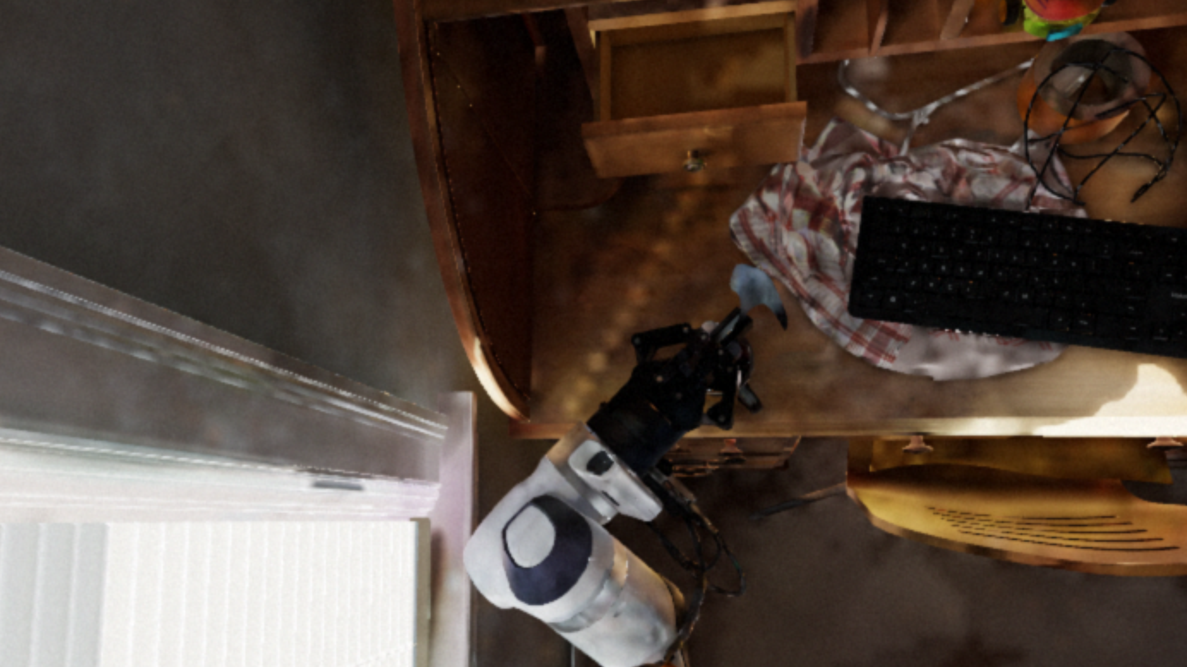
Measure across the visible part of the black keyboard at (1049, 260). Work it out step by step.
True span ≈ 13.4 cm
Opposite edges: (1040, 340), (1055, 214)
Span in pixels = √((1055 - 1040)² + (340 - 214)²) = 127 px
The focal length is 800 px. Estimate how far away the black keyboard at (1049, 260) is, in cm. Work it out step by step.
Distance = focal length · true span / span in pixels = 800 · 13.4 / 127 = 84.4 cm
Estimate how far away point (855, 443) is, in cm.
120.1
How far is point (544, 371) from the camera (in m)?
0.973
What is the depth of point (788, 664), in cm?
154.8
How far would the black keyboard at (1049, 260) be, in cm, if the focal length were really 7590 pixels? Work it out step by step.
Distance = focal length · true span / span in pixels = 7590 · 13.4 / 127 = 800.8 cm
